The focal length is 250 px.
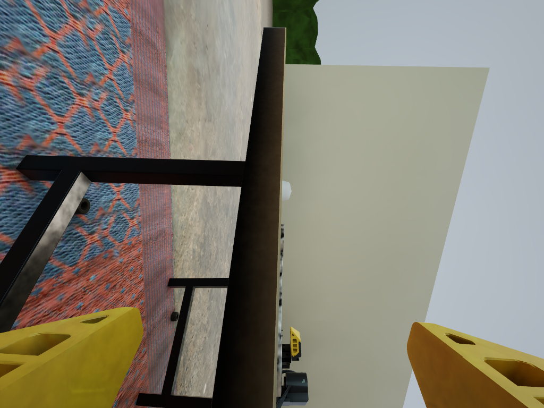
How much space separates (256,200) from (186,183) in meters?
0.187

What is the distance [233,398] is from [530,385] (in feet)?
0.253

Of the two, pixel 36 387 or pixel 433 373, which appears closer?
pixel 36 387

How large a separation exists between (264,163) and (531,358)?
0.112 meters

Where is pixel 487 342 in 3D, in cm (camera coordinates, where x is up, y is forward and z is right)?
(-3.8, 7.0, 6.0)

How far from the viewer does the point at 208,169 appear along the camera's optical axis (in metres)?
0.268

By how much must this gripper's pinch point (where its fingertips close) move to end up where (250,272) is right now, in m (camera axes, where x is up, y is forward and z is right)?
(0.016, 0.010, -0.008)

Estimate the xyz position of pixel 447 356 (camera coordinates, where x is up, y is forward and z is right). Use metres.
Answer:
(-0.041, 0.068, 0.047)

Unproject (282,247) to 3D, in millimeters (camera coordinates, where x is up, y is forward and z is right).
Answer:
(-53, 308, 13)

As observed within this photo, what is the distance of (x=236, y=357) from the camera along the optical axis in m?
0.082

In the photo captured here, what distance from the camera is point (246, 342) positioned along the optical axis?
0.277ft

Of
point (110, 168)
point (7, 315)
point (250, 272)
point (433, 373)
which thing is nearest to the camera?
point (433, 373)

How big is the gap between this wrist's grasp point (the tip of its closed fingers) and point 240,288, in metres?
0.017

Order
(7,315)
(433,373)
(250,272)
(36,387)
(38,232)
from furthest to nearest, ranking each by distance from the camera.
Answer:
(38,232) > (7,315) > (250,272) > (433,373) > (36,387)

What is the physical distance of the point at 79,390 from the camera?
64 millimetres

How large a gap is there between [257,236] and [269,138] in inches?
2.34

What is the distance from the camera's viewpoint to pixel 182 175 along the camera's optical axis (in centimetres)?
26.7

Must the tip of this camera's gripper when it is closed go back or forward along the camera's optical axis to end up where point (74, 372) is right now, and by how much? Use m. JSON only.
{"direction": "back", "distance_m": 0.025}

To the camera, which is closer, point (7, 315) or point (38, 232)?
point (7, 315)

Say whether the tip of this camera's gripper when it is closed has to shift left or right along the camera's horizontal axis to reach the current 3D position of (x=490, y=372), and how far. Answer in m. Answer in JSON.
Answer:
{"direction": "right", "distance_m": 0.049}

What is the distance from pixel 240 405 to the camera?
2.96 inches

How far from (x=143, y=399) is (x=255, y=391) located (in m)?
0.630

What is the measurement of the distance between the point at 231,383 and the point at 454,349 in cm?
6.4

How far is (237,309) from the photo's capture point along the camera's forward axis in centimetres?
9.0

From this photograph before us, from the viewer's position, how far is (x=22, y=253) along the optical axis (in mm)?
217

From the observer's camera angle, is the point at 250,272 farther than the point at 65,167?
No

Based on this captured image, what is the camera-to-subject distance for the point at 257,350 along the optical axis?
0.272 ft
